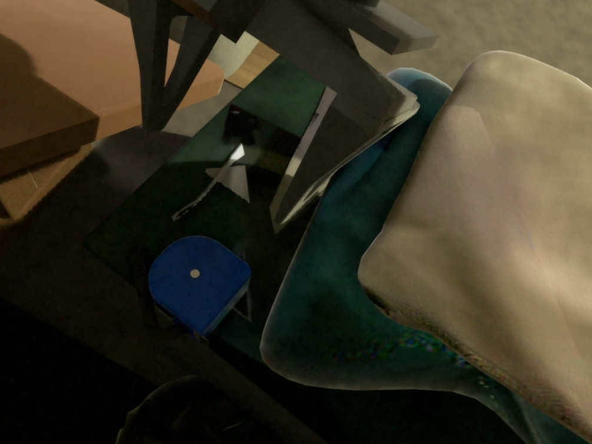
Would you say the blue d-shaped case near (178, 292) or the thin paper shaving near (231, 159) is farther from the camera?
(A) the thin paper shaving
(B) the blue d-shaped case
(A)
Which is more close to camera, point (44, 294) or the white paper scrap near (239, 180)?
(A) the white paper scrap near (239, 180)
(B) point (44, 294)
(A)
So how far is point (203, 275) from the blue d-shaped case near (178, 292), in cm? A rough figure will do.
2 cm
How far off is point (125, 343) from whoever took this picture?
(A) 58 cm
(B) 28 cm
(C) 14 cm
(A)
the depth at point (203, 275)?
(A) 42 cm
(B) 64 cm
(A)
